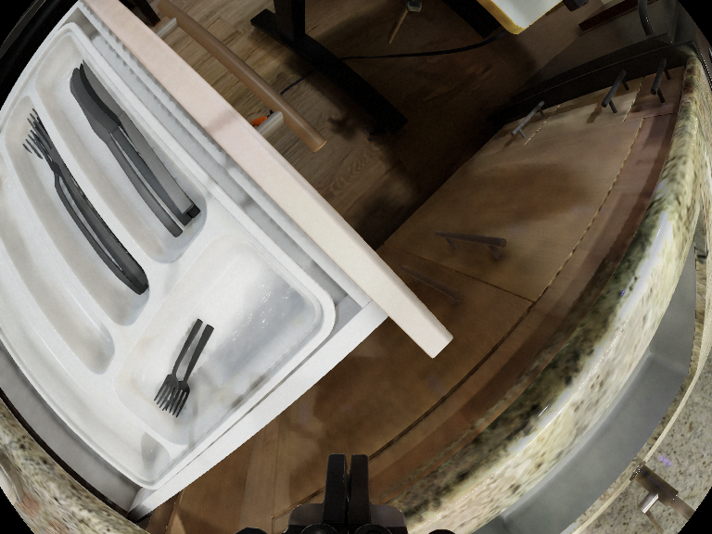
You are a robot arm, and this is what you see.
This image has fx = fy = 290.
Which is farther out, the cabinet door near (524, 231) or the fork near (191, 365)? the cabinet door
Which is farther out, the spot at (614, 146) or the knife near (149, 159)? the spot at (614, 146)
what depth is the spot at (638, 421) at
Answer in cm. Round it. 33 centimetres
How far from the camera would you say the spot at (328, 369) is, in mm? 185 millimetres
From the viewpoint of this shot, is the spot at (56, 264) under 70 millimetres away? no
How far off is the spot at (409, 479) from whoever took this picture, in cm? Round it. 20 centimetres
